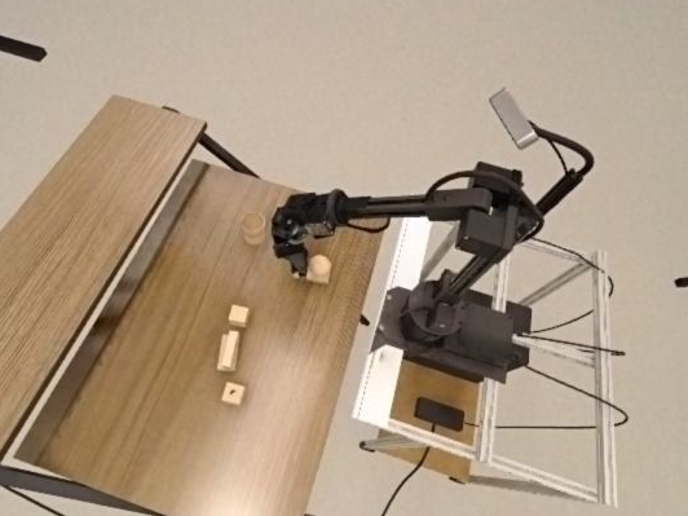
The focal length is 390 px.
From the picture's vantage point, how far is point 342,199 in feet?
1.682

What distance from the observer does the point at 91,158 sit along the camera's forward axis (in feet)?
2.200

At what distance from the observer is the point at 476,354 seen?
0.708 metres

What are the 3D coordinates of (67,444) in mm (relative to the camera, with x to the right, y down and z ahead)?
(-434, 293, 586)

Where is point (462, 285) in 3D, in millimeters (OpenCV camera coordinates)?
(171, 40, 584)

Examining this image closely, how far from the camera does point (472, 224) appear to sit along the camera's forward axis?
1.326 ft

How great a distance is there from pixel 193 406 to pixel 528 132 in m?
0.648

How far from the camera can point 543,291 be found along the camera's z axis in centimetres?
108.0

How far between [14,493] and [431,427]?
1.261m

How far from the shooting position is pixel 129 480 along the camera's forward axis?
1.896ft

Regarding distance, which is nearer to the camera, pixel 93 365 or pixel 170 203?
pixel 93 365

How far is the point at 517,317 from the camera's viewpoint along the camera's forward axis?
106.8 centimetres

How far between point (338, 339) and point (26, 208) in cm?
57.5

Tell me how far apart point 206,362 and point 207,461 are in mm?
154

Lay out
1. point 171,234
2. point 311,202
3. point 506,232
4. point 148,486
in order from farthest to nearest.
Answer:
point 171,234, point 148,486, point 311,202, point 506,232

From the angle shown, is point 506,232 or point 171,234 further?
point 171,234

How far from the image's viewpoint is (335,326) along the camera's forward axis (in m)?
0.732
